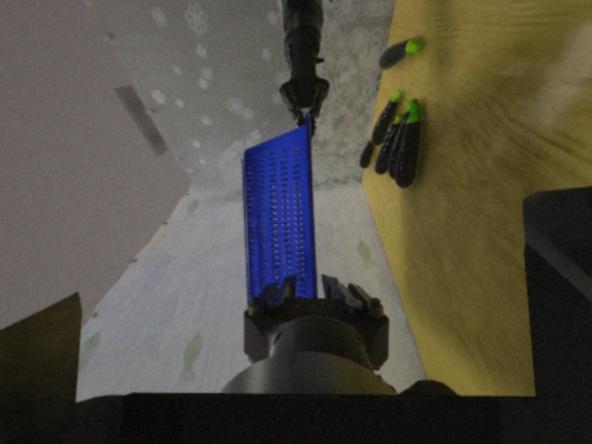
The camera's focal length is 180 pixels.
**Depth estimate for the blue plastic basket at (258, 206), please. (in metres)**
About 0.26 metres.

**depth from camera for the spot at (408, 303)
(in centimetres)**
About 46 centimetres.

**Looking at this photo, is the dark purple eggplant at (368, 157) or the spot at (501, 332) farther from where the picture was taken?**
The dark purple eggplant at (368, 157).

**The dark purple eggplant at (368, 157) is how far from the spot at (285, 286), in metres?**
About 0.65 metres.

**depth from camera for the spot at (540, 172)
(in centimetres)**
About 18 centimetres.

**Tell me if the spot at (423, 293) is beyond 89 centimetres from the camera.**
No.

